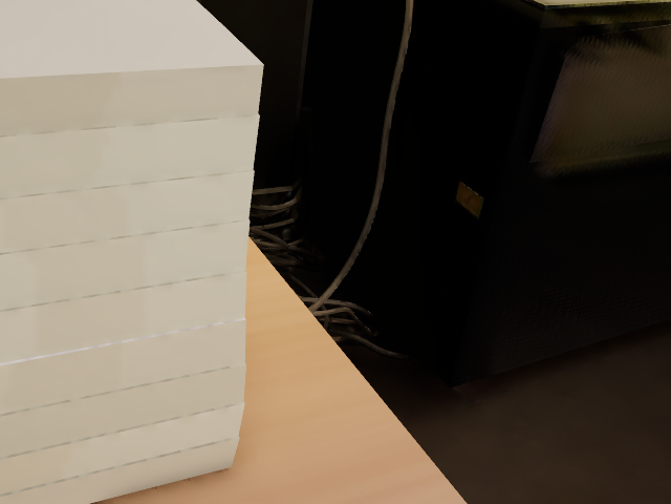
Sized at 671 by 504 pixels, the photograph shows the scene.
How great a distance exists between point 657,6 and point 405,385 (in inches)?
29.32

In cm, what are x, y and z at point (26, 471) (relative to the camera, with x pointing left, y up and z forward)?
(8.6, -6.1, 24.7)

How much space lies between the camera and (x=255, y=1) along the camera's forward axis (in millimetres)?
1864

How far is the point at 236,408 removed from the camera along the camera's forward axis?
10.70 inches

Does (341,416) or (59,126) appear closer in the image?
(59,126)

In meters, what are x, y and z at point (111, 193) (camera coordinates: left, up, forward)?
(0.056, 0.015, 0.223)

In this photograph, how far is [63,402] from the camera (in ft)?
0.793

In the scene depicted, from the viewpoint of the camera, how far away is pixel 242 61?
228 millimetres

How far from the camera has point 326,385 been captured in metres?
0.325

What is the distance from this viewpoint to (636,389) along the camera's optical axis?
1.668 metres

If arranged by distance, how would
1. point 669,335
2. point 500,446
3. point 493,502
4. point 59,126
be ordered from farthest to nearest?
point 669,335 → point 500,446 → point 493,502 → point 59,126

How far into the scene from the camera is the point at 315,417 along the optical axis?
1.017 ft

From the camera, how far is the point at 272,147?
1.930m

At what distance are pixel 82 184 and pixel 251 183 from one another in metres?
0.045

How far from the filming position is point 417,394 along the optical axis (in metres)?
1.576

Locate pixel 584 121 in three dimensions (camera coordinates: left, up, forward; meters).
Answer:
(-0.365, 0.192, 1.317)

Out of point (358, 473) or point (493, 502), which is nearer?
point (358, 473)

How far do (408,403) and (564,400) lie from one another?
0.292 m

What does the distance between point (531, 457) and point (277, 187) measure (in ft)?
2.528

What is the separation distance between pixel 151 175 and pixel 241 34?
1.790m

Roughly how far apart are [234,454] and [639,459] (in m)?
1.365

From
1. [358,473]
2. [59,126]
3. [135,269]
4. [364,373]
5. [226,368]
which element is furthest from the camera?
[364,373]

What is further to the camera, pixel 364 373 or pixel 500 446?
pixel 364 373
